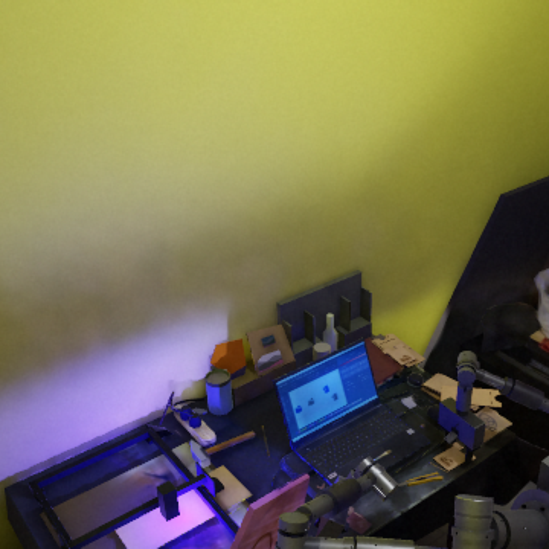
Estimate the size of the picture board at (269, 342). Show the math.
True span ≈ 14.2 cm
Opposite edges: (265, 328), (276, 368)
Apparent span = √((276 − 265)² + (368 − 328)²) = 41 px
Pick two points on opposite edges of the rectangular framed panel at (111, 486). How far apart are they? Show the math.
True span ≈ 55.8 cm
Opposite edges: (29, 486), (224, 486)
Apparent span = 224 − 29 = 195 px
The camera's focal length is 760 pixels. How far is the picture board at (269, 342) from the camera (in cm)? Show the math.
Depth = focal length × true span / apparent span = 760 × 14.2 / 41 = 263.2 cm
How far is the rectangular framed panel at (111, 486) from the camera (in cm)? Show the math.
Depth = focal length × true span / apparent span = 760 × 55.8 / 195 = 217.5 cm
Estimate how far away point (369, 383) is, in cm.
249.9
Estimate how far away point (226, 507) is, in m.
2.150
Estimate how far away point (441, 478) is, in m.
2.254
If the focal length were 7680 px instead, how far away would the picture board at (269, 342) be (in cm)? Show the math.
Depth = focal length × true span / apparent span = 7680 × 14.2 / 41 = 2659.9 cm
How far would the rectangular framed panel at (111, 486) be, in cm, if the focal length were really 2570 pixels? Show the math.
Depth = focal length × true span / apparent span = 2570 × 55.8 / 195 = 735.4 cm
